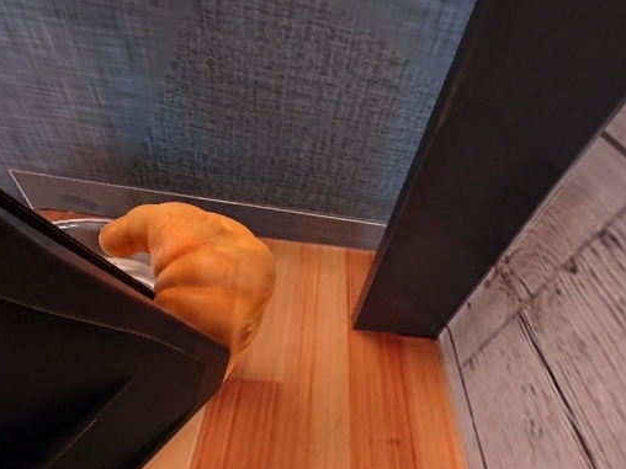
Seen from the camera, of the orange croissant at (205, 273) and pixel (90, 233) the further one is pixel (90, 233).
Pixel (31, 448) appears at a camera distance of 0.038 meters.
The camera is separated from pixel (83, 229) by 0.162 meters.
